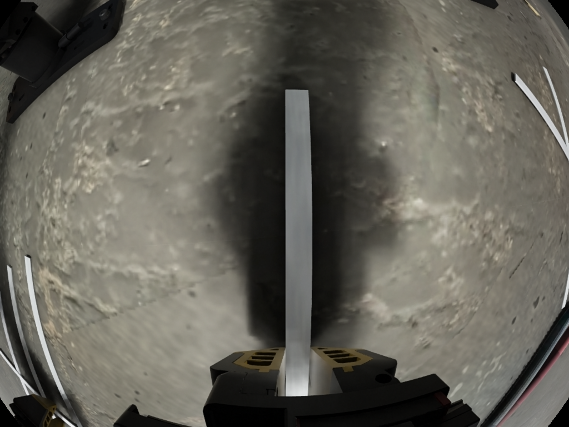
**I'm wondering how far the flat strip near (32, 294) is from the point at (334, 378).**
288 mm

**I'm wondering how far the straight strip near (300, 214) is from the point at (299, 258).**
23 mm

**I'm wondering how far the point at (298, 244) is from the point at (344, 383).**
74 mm

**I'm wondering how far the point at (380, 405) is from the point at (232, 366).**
54 mm

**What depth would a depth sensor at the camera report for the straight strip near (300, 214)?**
124 mm

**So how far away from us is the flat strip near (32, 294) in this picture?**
129 mm

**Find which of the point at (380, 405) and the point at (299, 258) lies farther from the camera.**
the point at (299, 258)

